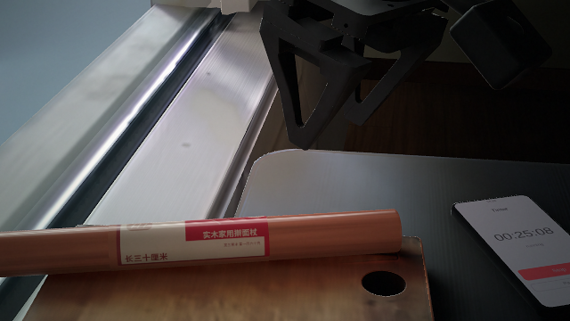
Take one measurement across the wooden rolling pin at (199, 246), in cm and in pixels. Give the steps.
True span: about 3.1 cm
Opposite edges: (198, 220), (201, 264)
Span in the image = sqrt((201 - 198)^2 + (264 - 220)^2) = 44 px
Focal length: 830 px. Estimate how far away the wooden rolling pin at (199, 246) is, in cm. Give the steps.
Distance from the camera = focal length * true span / span in the image = 830 * 3.1 / 44 = 58.5 cm
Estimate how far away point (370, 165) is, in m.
0.78
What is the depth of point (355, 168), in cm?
77.3
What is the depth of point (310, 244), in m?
0.58
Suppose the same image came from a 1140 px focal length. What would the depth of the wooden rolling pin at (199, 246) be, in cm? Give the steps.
Distance from the camera = focal length * true span / span in the image = 1140 * 3.1 / 44 = 80.3 cm
